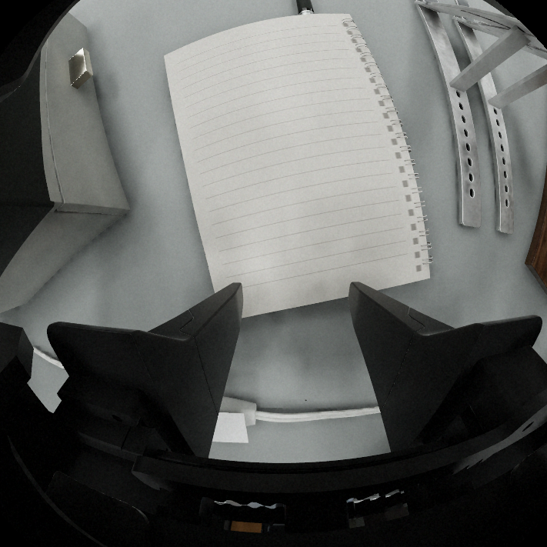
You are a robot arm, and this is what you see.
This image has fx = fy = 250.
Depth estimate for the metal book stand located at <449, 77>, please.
11.4cm.
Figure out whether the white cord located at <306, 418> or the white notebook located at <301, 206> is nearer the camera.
The white notebook.
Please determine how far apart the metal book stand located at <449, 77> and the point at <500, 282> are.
17.3cm.
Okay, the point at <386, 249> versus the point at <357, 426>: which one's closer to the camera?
The point at <386, 249>.
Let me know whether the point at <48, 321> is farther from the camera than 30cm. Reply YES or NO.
NO.
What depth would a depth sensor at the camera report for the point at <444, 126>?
12.8cm.
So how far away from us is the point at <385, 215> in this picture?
12.6cm.
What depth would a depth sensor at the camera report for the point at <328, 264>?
13.4cm.
